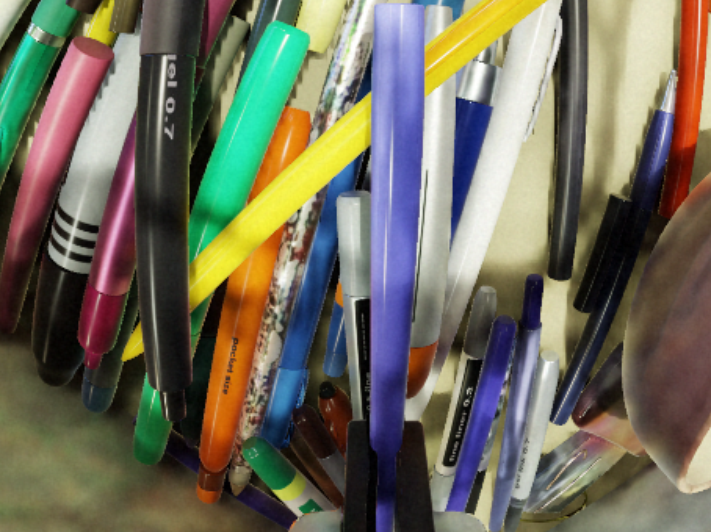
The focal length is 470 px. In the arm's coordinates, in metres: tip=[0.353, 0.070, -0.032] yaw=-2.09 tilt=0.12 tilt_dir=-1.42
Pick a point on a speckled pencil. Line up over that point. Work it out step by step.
Speckled pencil: at (268, 337)
Going straight down, the gripper lands at: (380, 423)
Gap right in the picture ≈ -0.028 m
Gap up in the picture ≈ 0.028 m
Picture right, in the arm's axes = (cos(yaw), sin(yaw)) = (cos(-2.09), sin(-2.09)) = (-0.496, -0.868)
Picture up, in the arm's axes = (-sin(yaw), cos(yaw)) = (0.868, -0.496)
Move = gap right × picture right + gap up × picture up = -0.028 × (-0.496, -0.868) + 0.028 × (0.868, -0.496) = (0.038, 0.010) m
Goal = tip + move = (0.353, 0.070) + (0.038, 0.010) = (0.391, 0.080) m
Distance to move = √(0.038² + 0.010²) = 0.039 m
Lined up before the move (within 0.02 m)? 0.039 ≥ 0.02, so no
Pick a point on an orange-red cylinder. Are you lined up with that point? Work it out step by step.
Orange-red cylinder: at (688, 132)
Going straight down, the gripper lands at: (380, 423)
Gap right in the picture ≈ 0.090 m
Gap up in the picture ≈ 0.082 m
Picture right, in the arm's axes = (cos(yaw), sin(yaw)) = (cos(-2.09), sin(-2.09)) = (-0.496, -0.868)
Picture up, in the arm's axes = (-sin(yaw), cos(yaw)) = (0.868, -0.496)
Move = gap right × picture right + gap up × picture up = 0.090 × (-0.496, -0.868) + 0.082 × (0.868, -0.496) = (0.027, -0.119) m
Goal = tip + move = (0.353, 0.070) + (0.027, -0.119) = (0.380, -0.049) m
Distance to move = √(0.027² + (-0.119)²) = 0.122 m
Lined up (within 0.02 m)? 0.122 ≥ 0.02, so no
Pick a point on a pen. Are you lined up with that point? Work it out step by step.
Pen: at (516, 426)
Going straight down, the gripper lands at: (380, 423)
Gap right in the picture ≈ 0.050 m
Gap up in the picture ≈ -0.022 m
Picture right, in the arm's axes = (cos(yaw), sin(yaw)) = (cos(-2.09), sin(-2.09)) = (-0.496, -0.868)
Picture up, in the arm's axes = (-sin(yaw), cos(yaw)) = (0.868, -0.496)
Move = gap right × picture right + gap up × picture up = 0.050 × (-0.496, -0.868) + (-0.022) × (0.868, -0.496) = (-0.044, -0.032) m
Goal = tip + move = (0.353, 0.070) + (-0.044, -0.032) = (0.309, 0.038) m
Distance to move = √((-0.044)² + (-0.032)²) = 0.054 m
Lined up (within 0.02 m)? 0.054 ≥ 0.02, so no
